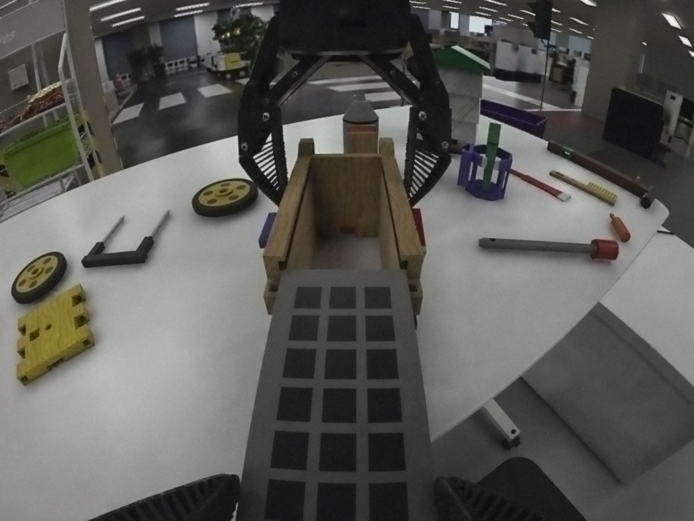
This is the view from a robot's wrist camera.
0.4 m forward along the gripper axis — would that still leave it short of the wheel at [44, 279]?
(A) No
(B) Yes
Answer:
A
0.1 m forward along the gripper axis — would that still leave it short of the blue cage at [464, 171]?
(A) No
(B) Yes
Answer:
B
0.2 m forward along the gripper axis — would that still leave it short of the board at [53, 319]?
(A) No
(B) Yes
Answer:
A
0.3 m forward along the gripper axis — would that still leave it short of the axle at [604, 252]?
(A) Yes
(B) No
Answer:
B
Would the gripper have to move left or right to meet the blue cage at [464, 171]?
(A) left
(B) right
Answer:
B
In the eye-in-hand camera, how far vertically is the blue cage at [464, 171] from the gripper's approach line?
(A) up by 0.129 m
(B) down by 0.129 m
Answer:
A
Must the jaws be moved left so they line up with the wheel at [44, 279]?
(A) No
(B) Yes
Answer:
B
